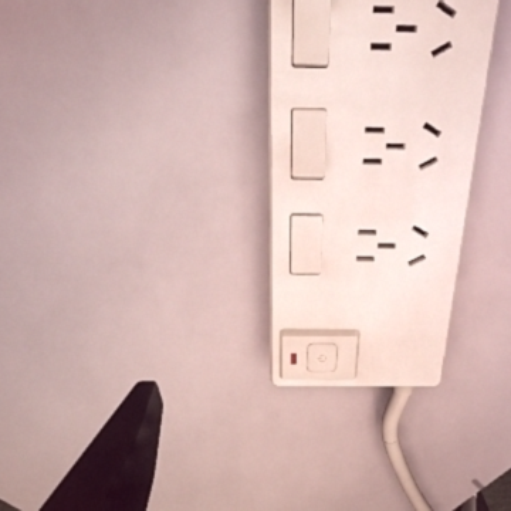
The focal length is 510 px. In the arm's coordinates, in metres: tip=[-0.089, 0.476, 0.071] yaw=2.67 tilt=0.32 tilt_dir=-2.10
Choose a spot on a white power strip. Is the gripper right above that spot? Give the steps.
White power strip: pixel (342, 276)
Spot straight below the gripper: (320, 222)
Offset right in the picture ≈ 0.010 m
Offset up in the picture ≈ -0.026 m
Picture right, in the arm's axes = (cos(yaw), sin(yaw)) = (cos(2.67), sin(2.67)) = (-0.891, 0.454)
Picture up, in the arm's axes = (-sin(yaw), cos(yaw)) = (-0.454, -0.891)
Move = offset right × picture right + offset up × picture up = 0.010 × (-0.891, 0.454) + (-0.026) × (-0.454, -0.891) = (0.003, 0.028) m
Target = tip + move = (-0.089, 0.476) + (0.003, 0.028) = (-0.086, 0.504) m
Length of the move = √(0.003² + 0.028²) = 0.028 m
Lined up (within 0.02 m)? 0.028 ≥ 0.02, so no
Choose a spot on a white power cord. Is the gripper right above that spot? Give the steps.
White power cord: pixel (408, 480)
Spot straight below the gripper: (320, 222)
Offset right in the picture ≈ 0.055 m
Offset up in the picture ≈ -0.170 m
Picture right, in the arm's axes = (cos(yaw), sin(yaw)) = (cos(2.67), sin(2.67)) = (-0.891, 0.454)
Picture up, in the arm's axes = (-sin(yaw), cos(yaw)) = (-0.454, -0.891)
Move = offset right × picture right + offset up × picture up = 0.055 × (-0.891, 0.454) + (-0.170) × (-0.454, -0.891) = (0.028, 0.176) m
Target = tip + move = (-0.089, 0.476) + (0.028, 0.176) = (-0.061, 0.652) m
Length of the move = √(0.028² + 0.176²) = 0.178 m
Lined up (within 0.02 m)? 0.178 ≥ 0.02, so no
